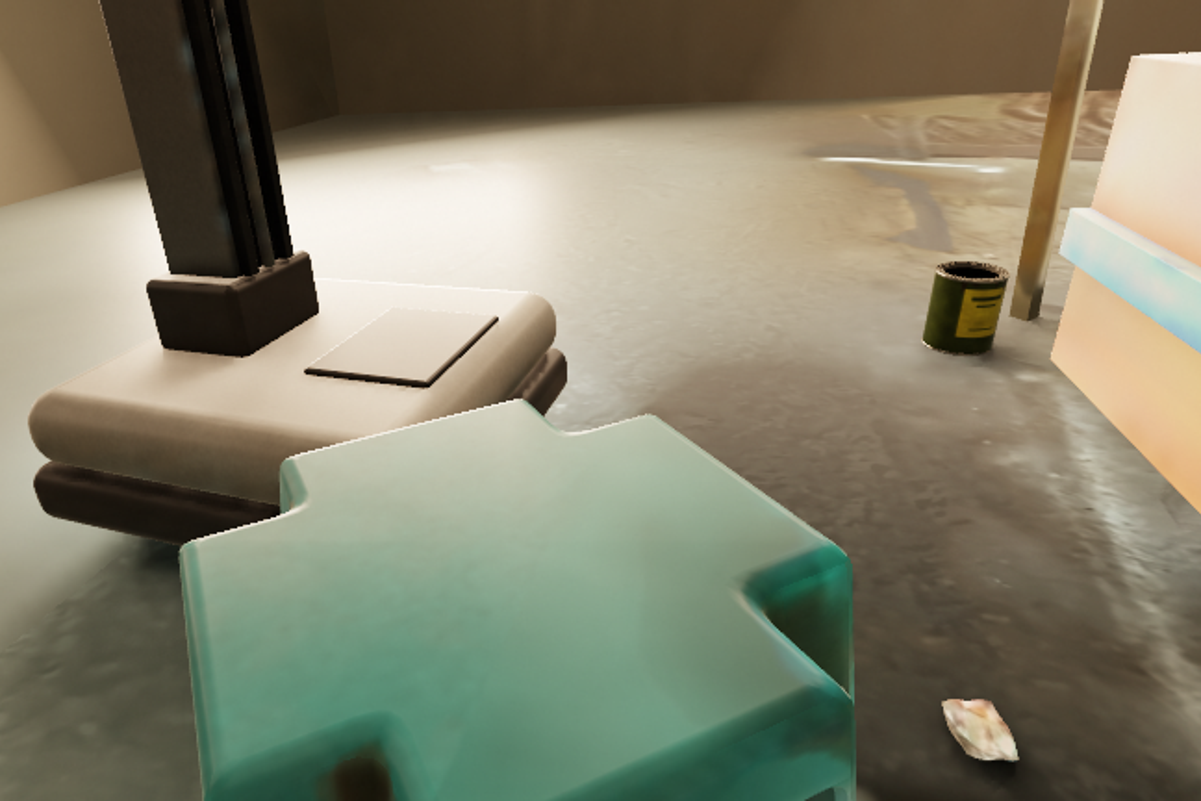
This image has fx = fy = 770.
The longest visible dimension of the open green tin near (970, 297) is 15.8 centimetres.
